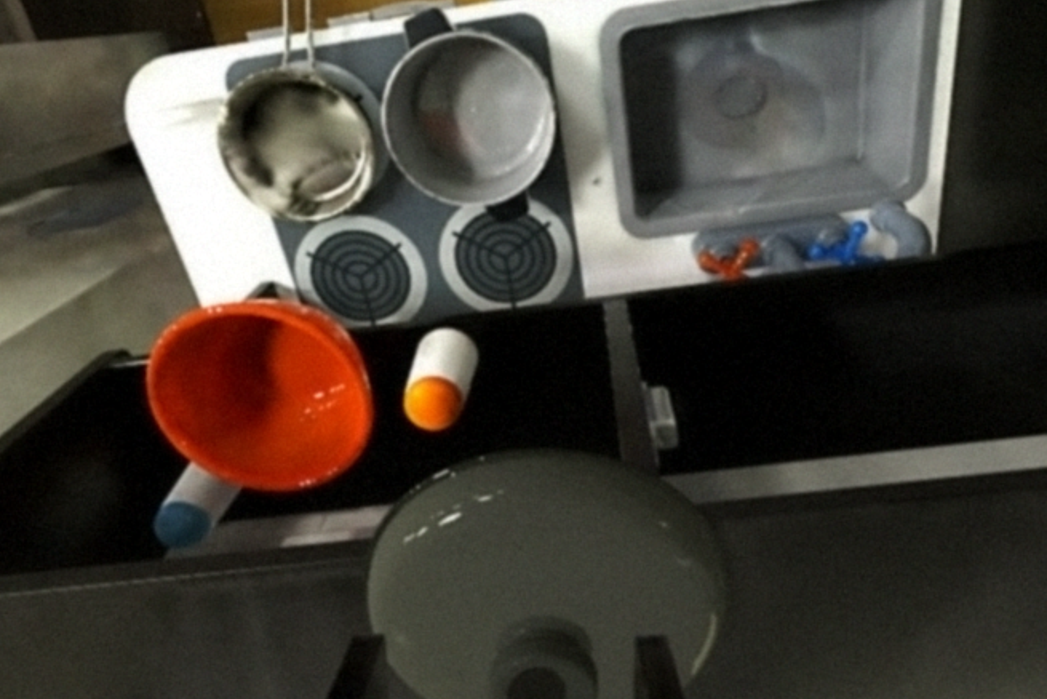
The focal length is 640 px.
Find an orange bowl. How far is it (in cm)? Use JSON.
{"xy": [306, 408], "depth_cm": 37.0}
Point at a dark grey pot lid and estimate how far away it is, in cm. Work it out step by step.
Pixel: (597, 559)
Opposite edges: (364, 591), (728, 591)
Size in the image = 728 − 364 = 364 px
Actual size ≈ 11.2 cm
Depth = focal length × actual size / size in the image = 640 × 11.2 / 364 = 19.7 cm
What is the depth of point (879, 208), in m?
0.434
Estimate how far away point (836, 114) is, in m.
0.580
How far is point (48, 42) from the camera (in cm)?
80.4
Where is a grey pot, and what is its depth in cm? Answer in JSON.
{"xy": [480, 111], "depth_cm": 51.1}
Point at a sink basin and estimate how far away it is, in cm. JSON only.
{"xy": [723, 88], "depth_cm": 57.2}
